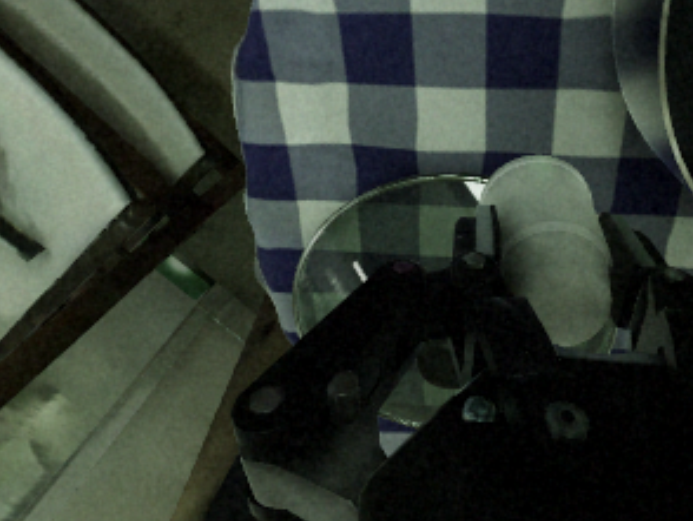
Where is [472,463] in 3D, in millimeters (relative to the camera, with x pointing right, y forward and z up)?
(20, 72, -31)

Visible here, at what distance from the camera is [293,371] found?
92mm

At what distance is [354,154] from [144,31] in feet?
3.186

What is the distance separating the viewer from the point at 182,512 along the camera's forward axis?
869 mm

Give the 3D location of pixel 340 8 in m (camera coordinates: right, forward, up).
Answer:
(0.000, 0.266, 0.145)

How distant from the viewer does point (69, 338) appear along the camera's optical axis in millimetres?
544

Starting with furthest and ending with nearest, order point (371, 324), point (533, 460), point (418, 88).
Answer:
point (418, 88), point (371, 324), point (533, 460)

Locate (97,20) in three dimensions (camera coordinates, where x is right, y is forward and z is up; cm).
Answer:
(-31.6, 68.6, 32.5)

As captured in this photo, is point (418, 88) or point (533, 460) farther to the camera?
point (418, 88)

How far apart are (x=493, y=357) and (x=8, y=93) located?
0.627m

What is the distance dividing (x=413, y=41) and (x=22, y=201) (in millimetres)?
555

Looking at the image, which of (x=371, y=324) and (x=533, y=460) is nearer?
(x=533, y=460)

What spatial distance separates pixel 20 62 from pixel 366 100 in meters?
0.454

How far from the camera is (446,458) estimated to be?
7.3cm

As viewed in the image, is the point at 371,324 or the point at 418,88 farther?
the point at 418,88

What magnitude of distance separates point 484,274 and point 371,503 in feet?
0.201

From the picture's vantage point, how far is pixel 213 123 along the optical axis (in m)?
1.158

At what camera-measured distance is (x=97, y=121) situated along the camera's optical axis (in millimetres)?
698

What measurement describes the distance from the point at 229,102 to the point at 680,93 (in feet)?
3.353

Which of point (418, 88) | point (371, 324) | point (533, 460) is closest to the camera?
point (533, 460)

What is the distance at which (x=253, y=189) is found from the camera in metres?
0.347

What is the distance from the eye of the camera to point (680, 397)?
2.85 inches

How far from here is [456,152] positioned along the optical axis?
11.54 inches
